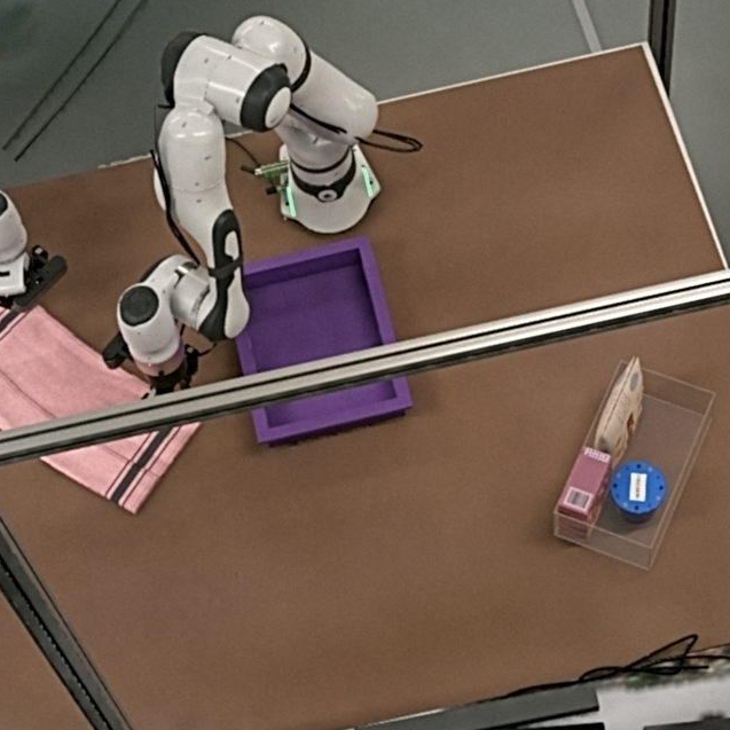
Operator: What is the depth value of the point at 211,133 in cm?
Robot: 316 centimeters.
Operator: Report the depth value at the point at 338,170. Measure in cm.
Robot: 364 centimeters.
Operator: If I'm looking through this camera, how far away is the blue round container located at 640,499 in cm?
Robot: 341 centimeters.
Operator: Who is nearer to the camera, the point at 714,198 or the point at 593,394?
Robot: The point at 593,394.
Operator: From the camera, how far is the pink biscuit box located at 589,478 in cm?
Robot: 339 centimeters.
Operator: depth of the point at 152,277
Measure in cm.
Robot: 337 centimeters.
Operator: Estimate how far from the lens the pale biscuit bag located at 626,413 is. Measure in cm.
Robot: 345 centimeters.
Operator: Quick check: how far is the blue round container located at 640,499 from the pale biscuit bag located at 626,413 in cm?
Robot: 15 centimeters.
